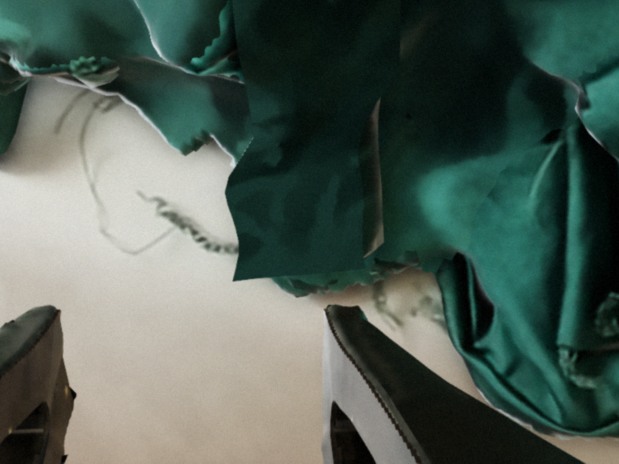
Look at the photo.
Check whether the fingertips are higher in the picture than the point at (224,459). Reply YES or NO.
YES.
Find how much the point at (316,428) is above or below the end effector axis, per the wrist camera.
Estimate: 3.4 inches down.
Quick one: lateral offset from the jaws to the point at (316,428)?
Roughly 1.2 inches right.
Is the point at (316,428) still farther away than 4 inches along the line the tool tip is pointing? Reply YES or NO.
NO.
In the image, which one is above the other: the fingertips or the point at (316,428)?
In the image, the fingertips are above the point at (316,428).
